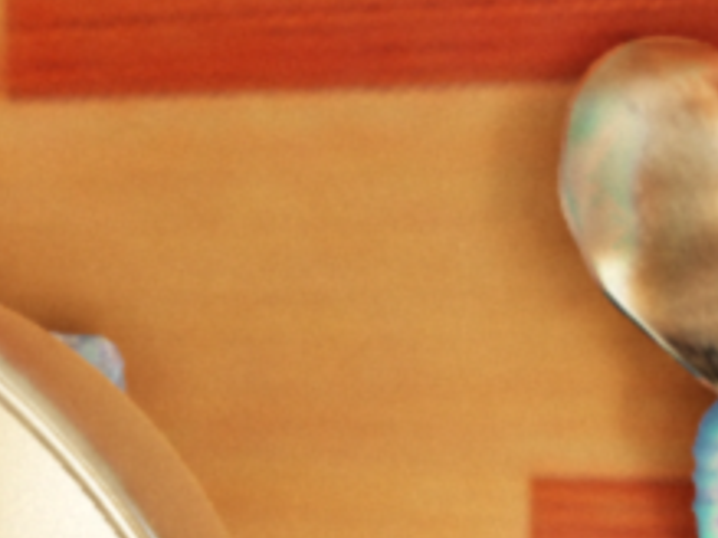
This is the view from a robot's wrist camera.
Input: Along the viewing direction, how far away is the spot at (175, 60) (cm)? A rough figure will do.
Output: 17 cm
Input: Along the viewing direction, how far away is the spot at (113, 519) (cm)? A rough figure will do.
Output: 8 cm
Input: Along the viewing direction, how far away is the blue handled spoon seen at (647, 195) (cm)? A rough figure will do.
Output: 15 cm
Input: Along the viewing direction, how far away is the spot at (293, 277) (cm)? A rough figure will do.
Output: 17 cm
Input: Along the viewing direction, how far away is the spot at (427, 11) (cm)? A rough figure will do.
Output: 17 cm
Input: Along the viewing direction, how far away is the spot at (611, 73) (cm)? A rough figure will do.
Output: 16 cm
